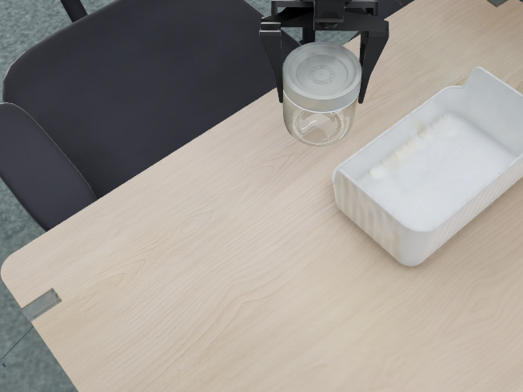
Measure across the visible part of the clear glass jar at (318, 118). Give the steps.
True size ≈ 7.4 cm
Opposite edges: (283, 118), (354, 120)
Apparent size = √((354 - 283)² + (120 - 118)²) = 71 px
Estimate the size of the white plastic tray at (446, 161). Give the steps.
True size ≈ 24.7 cm
Opposite edges: (362, 229), (521, 93)
Apparent size = √((521 - 362)² + (229 - 93)²) = 209 px
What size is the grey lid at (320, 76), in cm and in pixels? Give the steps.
True size ≈ 7.7 cm
Opposite edges: (283, 76), (361, 76)
Apparent size = 361 - 283 = 78 px
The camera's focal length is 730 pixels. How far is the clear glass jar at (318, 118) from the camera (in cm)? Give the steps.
Distance from the camera = focal length × true size / apparent size = 730 × 7.4 / 71 = 76.1 cm
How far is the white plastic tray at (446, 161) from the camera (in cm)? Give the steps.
Distance from the camera = focal length × true size / apparent size = 730 × 24.7 / 209 = 86.3 cm
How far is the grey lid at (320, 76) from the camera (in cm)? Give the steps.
Distance from the camera = focal length × true size / apparent size = 730 × 7.7 / 78 = 72.1 cm
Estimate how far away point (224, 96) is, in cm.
120.1
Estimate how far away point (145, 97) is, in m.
1.205
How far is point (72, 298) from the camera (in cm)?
81.4
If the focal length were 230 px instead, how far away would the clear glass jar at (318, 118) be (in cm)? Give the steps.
Distance from the camera = focal length × true size / apparent size = 230 × 7.4 / 71 = 24.0 cm
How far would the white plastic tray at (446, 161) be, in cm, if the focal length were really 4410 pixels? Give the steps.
Distance from the camera = focal length × true size / apparent size = 4410 × 24.7 / 209 = 521.2 cm
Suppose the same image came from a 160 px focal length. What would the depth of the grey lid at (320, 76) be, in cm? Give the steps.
Distance from the camera = focal length × true size / apparent size = 160 × 7.7 / 78 = 15.8 cm
